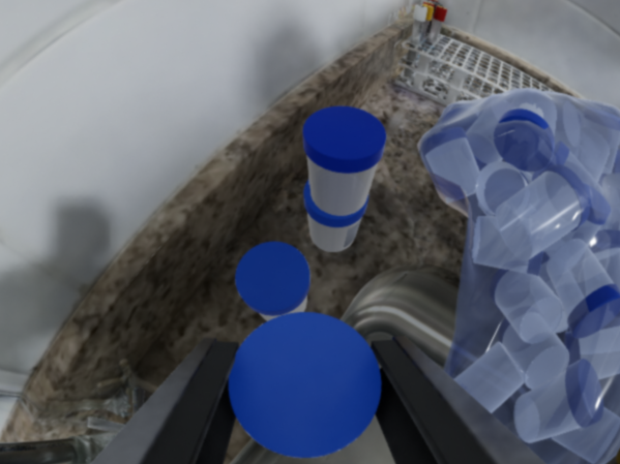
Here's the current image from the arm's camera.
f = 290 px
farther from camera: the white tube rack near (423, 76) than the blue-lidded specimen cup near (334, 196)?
yes
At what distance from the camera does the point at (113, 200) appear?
~141mm
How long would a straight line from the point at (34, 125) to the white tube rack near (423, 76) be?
~402mm
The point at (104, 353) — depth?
~152mm
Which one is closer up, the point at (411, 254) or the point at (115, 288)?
the point at (115, 288)
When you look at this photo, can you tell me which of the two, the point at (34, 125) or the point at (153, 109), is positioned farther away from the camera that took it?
the point at (153, 109)
